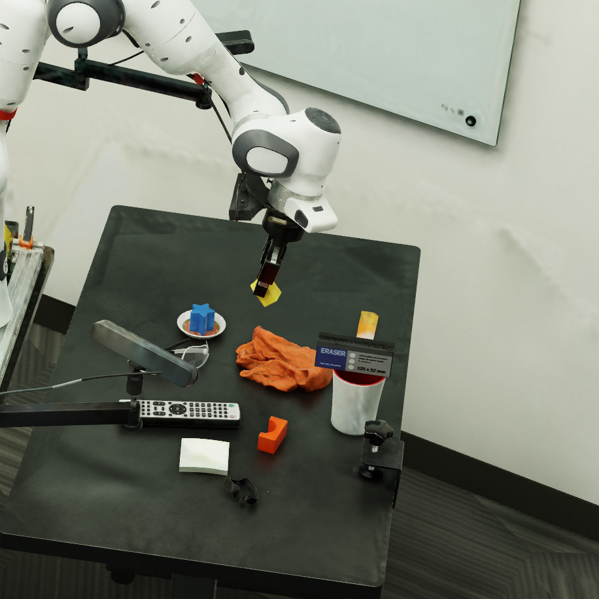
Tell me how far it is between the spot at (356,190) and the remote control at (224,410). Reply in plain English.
The segment joining the spot at (356,190) and the remote control at (224,410) has a length of 1.11 metres.
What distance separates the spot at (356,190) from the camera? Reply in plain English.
In this image, the depth of the spot at (356,190) is roughly 4.56 metres.
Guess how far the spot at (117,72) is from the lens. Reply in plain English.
The spot at (117,72) sits 4.06 metres from the camera.
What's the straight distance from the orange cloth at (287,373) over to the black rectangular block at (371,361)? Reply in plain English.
distance from the orange cloth at (287,373) to the black rectangular block at (371,361) is roughly 0.22 metres
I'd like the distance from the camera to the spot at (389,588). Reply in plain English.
The spot at (389,588) has a depth from the camera of 4.51 metres.
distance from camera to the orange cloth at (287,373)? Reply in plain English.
The orange cloth at (287,373) sits 3.68 metres from the camera.
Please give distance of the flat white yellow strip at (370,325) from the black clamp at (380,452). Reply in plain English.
Measured in 3D, the distance from the flat white yellow strip at (370,325) to the black clamp at (380,452) is 0.42 metres.
